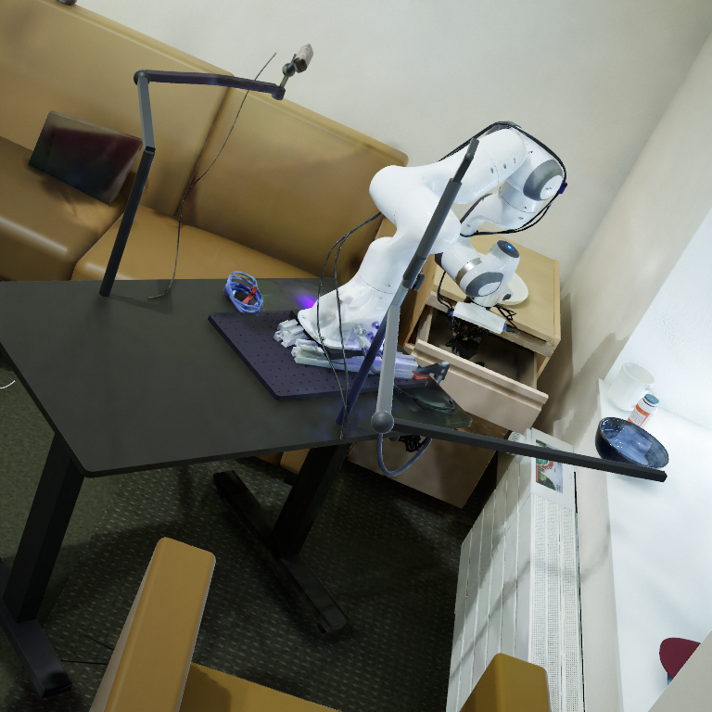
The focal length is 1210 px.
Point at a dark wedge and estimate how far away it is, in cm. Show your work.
Pixel: (63, 153)
Edges: (41, 130), (128, 174)
Size in the image = sqrt((128 - 41)**2 + (174 - 130)**2) = 97 px
Actual size ~ 28.2 cm
Distance from the camera = focal length * actual size / size in the image = 1210 * 28.2 / 97 = 351.8 cm
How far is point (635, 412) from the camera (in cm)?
297.8
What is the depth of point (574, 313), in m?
3.799
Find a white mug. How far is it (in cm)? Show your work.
Pixel: (624, 399)
Edges: (624, 410), (646, 369)
Size in the image = sqrt((646 - 624)**2 + (410 - 369)**2) = 47 px
Actual size ~ 12.3 cm
Distance from the camera = focal length * actual size / size in the image = 1210 * 12.3 / 47 = 316.7 cm
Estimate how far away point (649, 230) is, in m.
3.375
